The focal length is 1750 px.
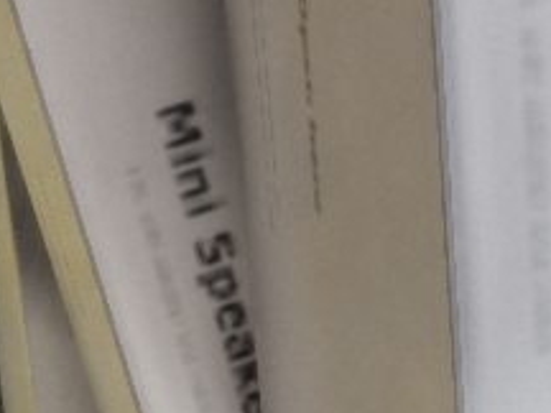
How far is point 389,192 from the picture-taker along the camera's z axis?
18.0 centimetres

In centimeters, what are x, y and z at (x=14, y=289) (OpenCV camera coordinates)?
(-5.1, 1.6, 34.5)

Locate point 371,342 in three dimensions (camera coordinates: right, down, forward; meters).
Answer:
(0.011, 0.015, 0.194)

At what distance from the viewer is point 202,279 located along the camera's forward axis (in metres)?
0.25

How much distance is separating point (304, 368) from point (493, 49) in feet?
0.24

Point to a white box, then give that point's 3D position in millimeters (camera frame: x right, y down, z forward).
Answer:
(133, 1), at (-19, -28, 240)

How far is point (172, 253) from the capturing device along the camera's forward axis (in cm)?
24.8

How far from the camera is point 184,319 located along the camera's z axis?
0.25 metres

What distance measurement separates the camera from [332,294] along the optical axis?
0.681 ft

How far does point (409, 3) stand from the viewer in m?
0.17

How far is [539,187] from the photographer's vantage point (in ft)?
0.55

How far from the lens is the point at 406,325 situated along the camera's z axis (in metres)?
0.18
